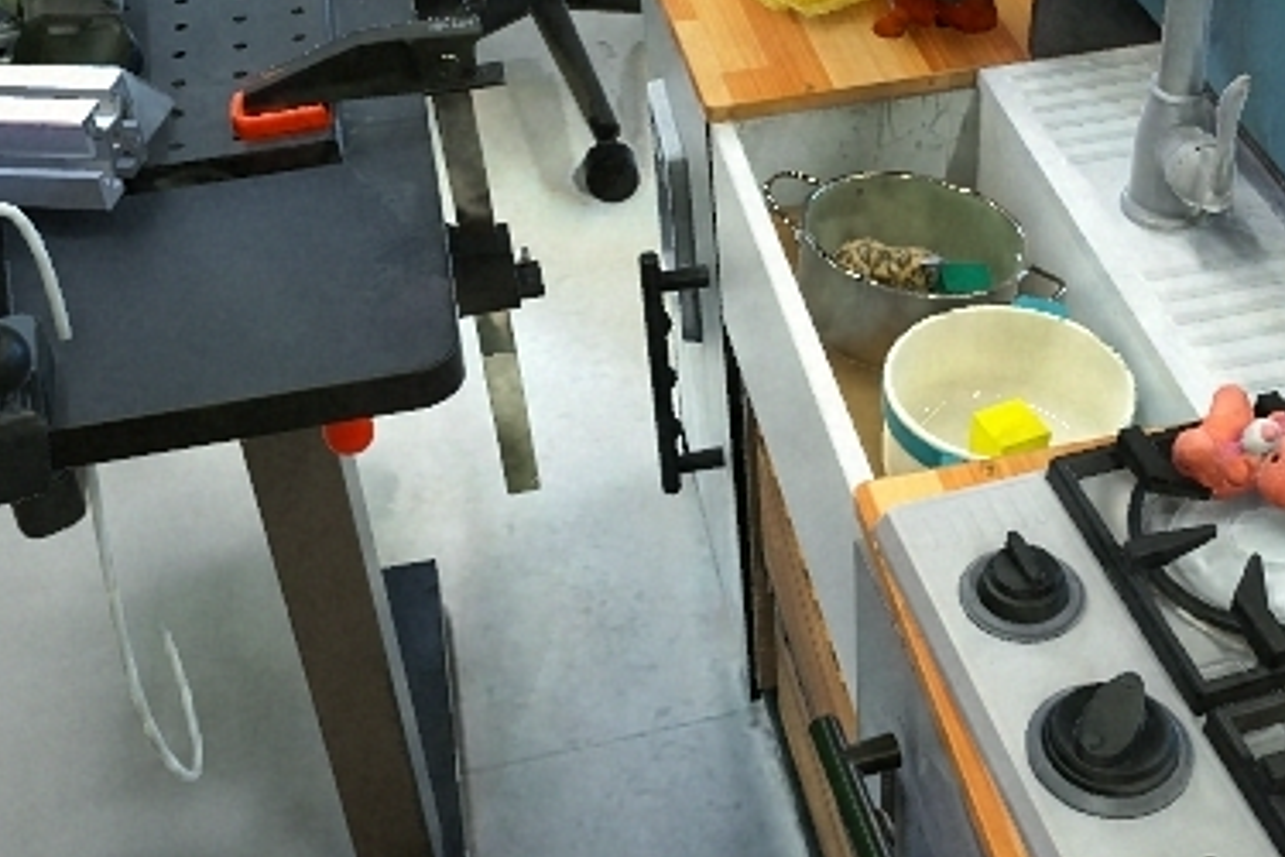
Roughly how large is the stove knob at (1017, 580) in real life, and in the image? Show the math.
Real size ≈ 3.5 cm
Endpoints: (987, 560), (1062, 610)
Apparent size = √((1062 - 987)² + (610 - 560)²) = 90 px
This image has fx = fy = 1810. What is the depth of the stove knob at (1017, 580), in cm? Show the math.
Distance from the camera = focal length · real size / apparent size = 1810 · 3.5 / 90 = 70.4 cm
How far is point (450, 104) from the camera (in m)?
0.746
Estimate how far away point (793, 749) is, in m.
1.296
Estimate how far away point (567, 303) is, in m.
1.855
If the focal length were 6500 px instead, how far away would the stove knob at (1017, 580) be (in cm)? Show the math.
Distance from the camera = focal length · real size / apparent size = 6500 · 3.5 / 90 = 252.8 cm
